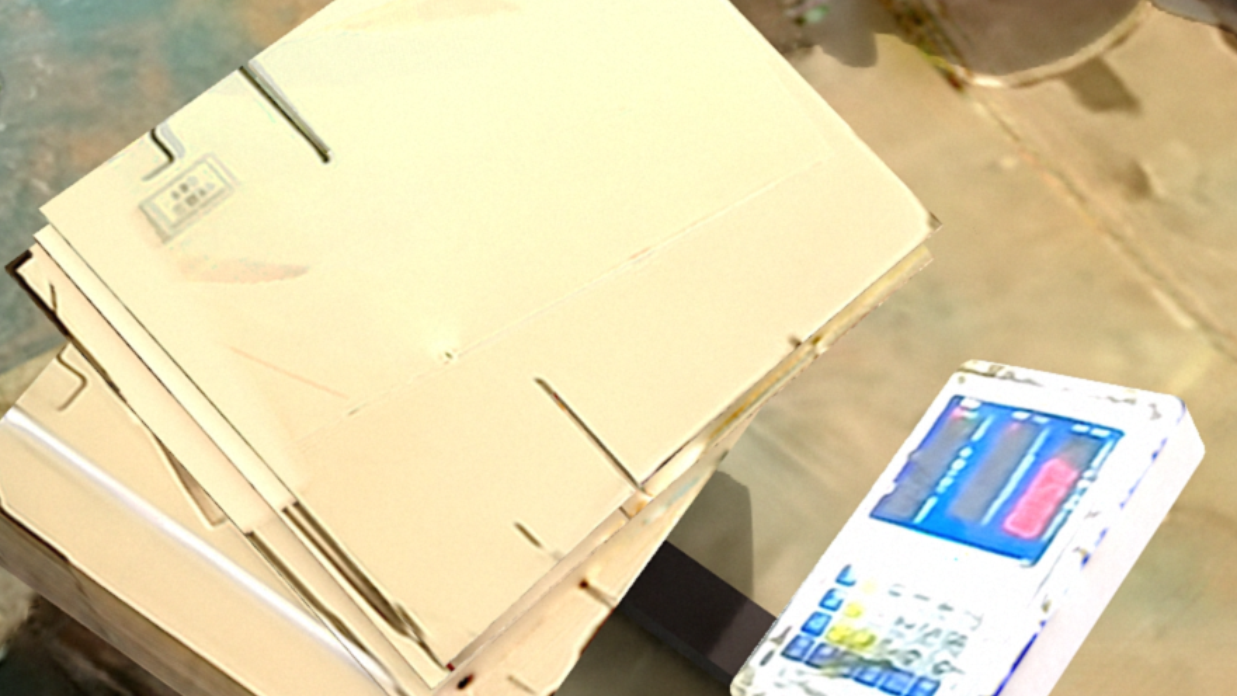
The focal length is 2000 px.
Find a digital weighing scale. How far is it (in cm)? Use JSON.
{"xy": [882, 686], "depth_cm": 95.7}
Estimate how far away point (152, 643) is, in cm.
110.0
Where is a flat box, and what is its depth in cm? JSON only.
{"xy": [478, 219], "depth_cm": 111.8}
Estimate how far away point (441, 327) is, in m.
1.093
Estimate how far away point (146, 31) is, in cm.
142.2
